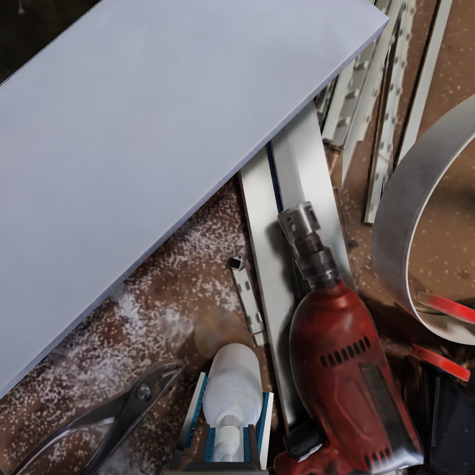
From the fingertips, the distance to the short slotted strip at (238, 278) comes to 0.144 meters.
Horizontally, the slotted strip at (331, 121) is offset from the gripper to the right.
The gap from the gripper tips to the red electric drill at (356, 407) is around 0.108 meters.
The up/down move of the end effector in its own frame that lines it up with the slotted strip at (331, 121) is 0.280 meters up.
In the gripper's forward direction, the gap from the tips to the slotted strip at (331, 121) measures 0.103 meters.
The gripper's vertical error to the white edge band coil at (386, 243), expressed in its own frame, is 0.127 meters up.
